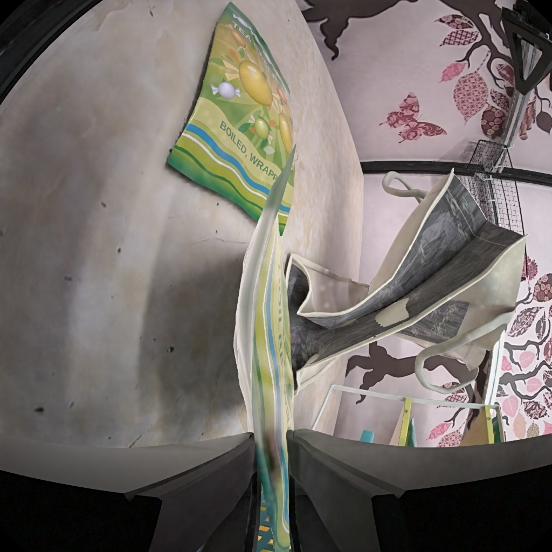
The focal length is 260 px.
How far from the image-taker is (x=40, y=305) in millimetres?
66

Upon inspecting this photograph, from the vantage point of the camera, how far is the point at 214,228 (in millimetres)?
155

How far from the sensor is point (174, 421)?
127 mm

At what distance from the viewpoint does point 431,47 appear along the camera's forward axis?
0.295 m

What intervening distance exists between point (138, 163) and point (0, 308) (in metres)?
0.086

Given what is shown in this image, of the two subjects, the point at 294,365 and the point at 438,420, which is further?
the point at 438,420

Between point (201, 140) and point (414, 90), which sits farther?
point (414, 90)

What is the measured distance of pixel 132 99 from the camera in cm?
8.8

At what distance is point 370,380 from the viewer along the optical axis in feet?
2.092

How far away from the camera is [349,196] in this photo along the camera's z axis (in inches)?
20.14

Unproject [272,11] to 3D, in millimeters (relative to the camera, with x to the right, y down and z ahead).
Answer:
(-4, -307, 184)

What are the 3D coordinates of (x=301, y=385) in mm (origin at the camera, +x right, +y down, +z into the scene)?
(32, 137, 300)

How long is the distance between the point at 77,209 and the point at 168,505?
0.346 feet

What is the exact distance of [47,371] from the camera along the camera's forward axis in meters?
0.066

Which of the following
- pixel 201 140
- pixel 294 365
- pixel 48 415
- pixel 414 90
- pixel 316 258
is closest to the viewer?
pixel 48 415

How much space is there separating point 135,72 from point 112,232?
0.268 ft

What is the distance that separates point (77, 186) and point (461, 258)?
318 mm

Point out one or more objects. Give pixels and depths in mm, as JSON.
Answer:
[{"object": "cream grocery bag", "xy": [422, 280], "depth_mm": 260}, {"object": "shelf rack", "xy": [483, 426], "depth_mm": 305}, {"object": "green yellow candy bag", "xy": [269, 323], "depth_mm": 68}]
